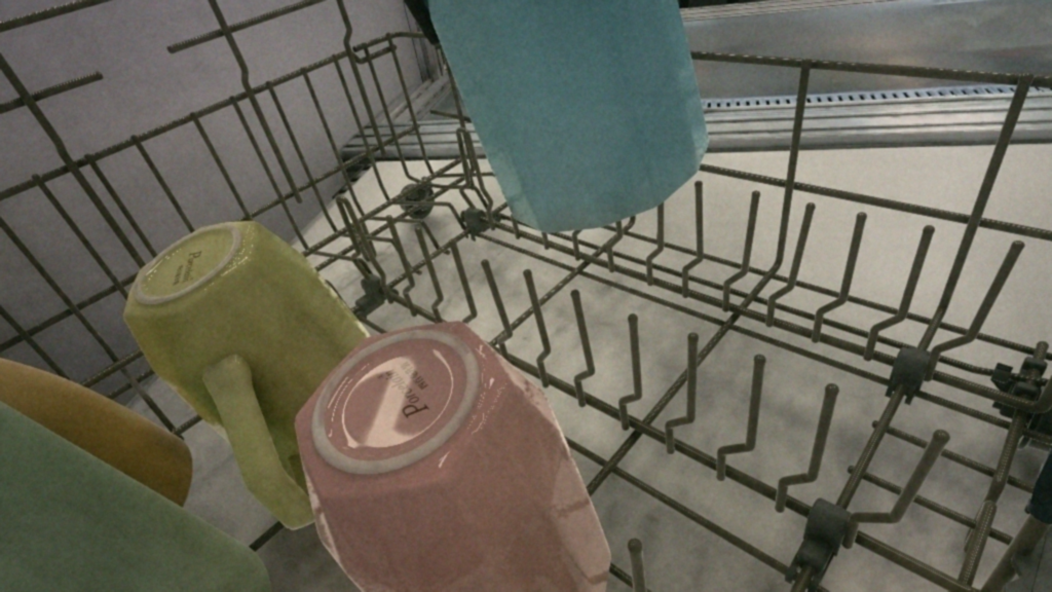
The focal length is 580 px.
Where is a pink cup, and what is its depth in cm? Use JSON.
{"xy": [395, 468], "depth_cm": 13.9}
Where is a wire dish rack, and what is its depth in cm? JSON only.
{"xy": [909, 366], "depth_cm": 27.3}
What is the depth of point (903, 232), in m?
0.443
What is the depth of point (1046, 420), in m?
0.261
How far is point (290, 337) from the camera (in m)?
0.242
